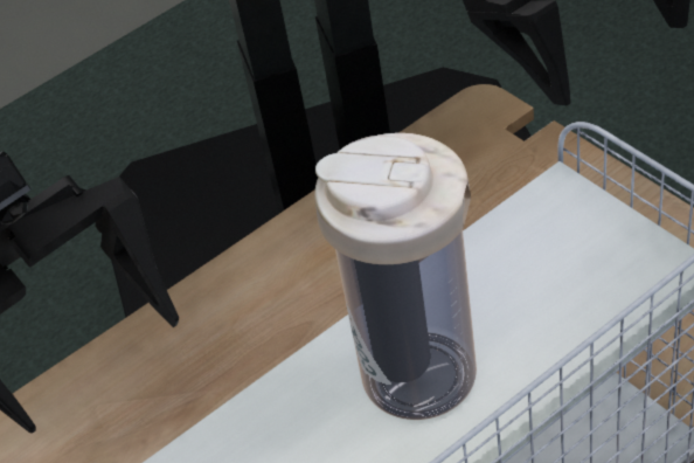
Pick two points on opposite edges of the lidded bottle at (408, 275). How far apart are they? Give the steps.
Real span ≈ 7.0 cm
Edge pixels: (341, 278), (467, 274)
Span in pixels = sqrt((467 - 341)^2 + (278 - 274)^2) = 126 px
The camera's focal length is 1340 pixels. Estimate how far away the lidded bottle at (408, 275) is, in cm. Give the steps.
Distance = focal length * real span / span in pixels = 1340 * 7.0 / 126 = 74.4 cm
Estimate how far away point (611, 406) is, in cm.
103.4
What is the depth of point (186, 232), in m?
1.836
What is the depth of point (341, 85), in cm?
151.2
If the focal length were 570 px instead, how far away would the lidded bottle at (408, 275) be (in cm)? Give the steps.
Distance = focal length * real span / span in pixels = 570 * 7.0 / 126 = 31.7 cm
